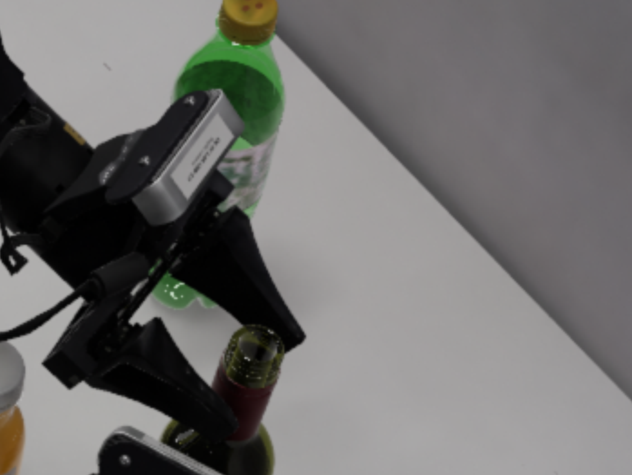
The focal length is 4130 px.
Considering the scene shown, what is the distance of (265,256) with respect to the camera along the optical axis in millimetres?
2389

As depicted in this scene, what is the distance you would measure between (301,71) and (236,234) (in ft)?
1.516

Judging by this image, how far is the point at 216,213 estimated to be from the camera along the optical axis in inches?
80.46

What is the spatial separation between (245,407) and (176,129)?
0.159 meters

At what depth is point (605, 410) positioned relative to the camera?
2363 mm

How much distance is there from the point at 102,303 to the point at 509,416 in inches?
17.11

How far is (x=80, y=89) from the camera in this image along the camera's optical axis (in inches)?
96.06

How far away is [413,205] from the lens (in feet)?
7.969

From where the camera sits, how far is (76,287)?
2.003 meters

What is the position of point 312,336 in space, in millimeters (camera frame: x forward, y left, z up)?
(2361, 2, -56)

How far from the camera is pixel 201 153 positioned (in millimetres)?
1952

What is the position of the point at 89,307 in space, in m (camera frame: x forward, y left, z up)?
(1.994, 0.109, -0.034)

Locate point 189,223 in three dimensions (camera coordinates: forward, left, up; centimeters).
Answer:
(204.1, 6.3, 0.7)

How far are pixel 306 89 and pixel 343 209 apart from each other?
3.53 inches

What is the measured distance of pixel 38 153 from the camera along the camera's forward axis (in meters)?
1.978

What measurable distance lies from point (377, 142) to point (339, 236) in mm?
76

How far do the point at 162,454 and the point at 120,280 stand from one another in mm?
94

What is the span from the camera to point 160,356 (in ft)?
6.490
